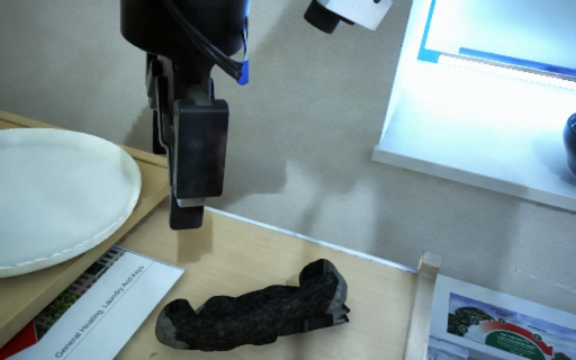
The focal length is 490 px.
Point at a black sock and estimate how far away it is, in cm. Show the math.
Location: (233, 325)
Edge pixels: (157, 338), (347, 287)
Apparent span = sqrt((347 - 157)^2 + (338 - 287)^2) = 197 px
True span ≈ 16.2 cm
Depth = focal length * true span / apparent span = 490 * 16.2 / 197 = 40.3 cm
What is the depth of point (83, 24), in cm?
68.8
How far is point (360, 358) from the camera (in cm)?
44.0
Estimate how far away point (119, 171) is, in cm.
57.8
